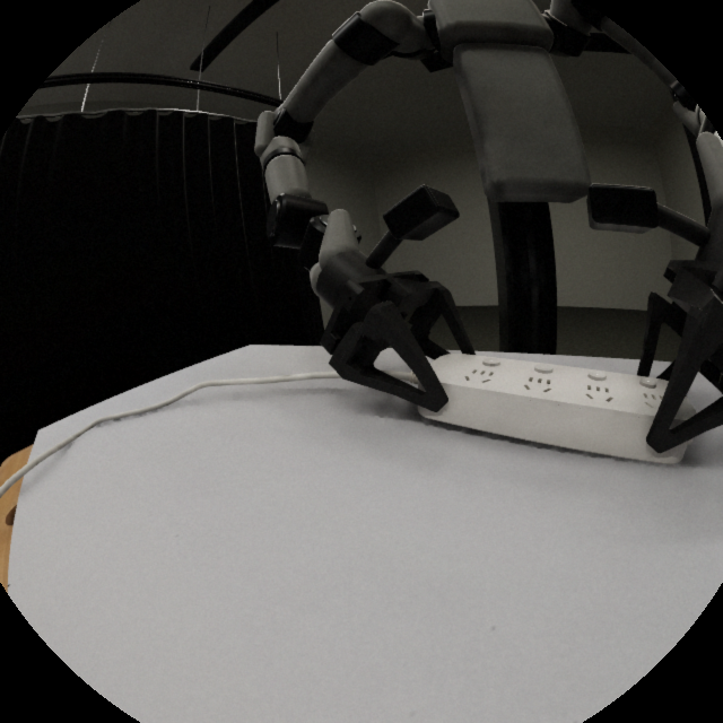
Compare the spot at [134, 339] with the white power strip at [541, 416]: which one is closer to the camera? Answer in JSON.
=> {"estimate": "white power strip at [541, 416]"}
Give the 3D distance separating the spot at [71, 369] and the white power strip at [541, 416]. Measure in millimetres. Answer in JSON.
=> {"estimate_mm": 1656}
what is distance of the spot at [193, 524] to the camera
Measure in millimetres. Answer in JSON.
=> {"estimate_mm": 126}
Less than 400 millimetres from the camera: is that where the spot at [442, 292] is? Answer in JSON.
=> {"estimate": true}
